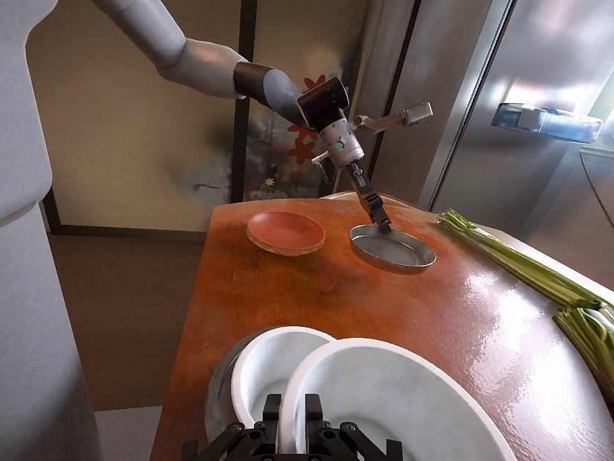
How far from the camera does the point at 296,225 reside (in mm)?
591

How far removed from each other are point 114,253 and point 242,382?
1.81 meters

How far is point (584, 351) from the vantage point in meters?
0.40

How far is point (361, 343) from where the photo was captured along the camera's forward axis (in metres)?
0.17

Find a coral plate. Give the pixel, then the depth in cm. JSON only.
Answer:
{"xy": [265, 225], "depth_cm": 56.7}

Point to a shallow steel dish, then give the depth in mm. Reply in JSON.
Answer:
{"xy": [367, 240], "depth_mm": 496}

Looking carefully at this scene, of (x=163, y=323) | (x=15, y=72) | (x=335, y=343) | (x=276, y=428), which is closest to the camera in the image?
(x=276, y=428)

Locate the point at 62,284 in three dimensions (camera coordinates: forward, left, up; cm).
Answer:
(132.5, 123.8, -27.3)

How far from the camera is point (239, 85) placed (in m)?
0.50

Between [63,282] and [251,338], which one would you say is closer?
[251,338]

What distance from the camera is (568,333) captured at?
433mm

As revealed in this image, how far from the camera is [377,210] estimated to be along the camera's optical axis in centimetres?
47.7

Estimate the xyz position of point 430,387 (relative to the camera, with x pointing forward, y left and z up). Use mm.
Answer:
(166, -73, -93)

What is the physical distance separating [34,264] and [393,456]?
30.6 centimetres

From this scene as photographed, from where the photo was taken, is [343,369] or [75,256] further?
[75,256]

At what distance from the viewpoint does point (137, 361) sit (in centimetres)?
104.9

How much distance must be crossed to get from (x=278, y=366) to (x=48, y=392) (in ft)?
0.78

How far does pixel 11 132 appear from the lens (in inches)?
8.05

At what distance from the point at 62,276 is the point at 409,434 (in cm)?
181.5
